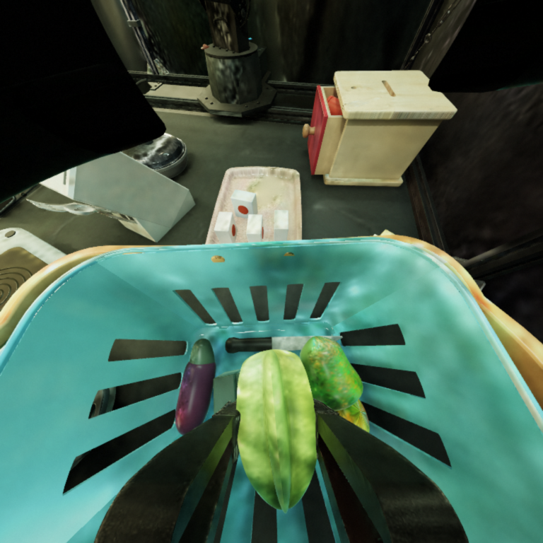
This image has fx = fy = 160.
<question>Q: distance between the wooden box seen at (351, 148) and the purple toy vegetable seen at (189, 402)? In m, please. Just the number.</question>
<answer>0.400</answer>
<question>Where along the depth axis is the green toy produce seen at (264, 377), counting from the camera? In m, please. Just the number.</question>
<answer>0.094</answer>
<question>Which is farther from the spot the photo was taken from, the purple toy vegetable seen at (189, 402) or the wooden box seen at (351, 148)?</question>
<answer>wooden box</answer>
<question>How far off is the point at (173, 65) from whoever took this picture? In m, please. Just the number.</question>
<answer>0.510</answer>
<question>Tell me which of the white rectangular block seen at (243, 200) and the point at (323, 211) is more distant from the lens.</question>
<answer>point at (323, 211)</answer>
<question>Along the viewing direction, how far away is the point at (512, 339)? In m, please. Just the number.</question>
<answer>0.079</answer>
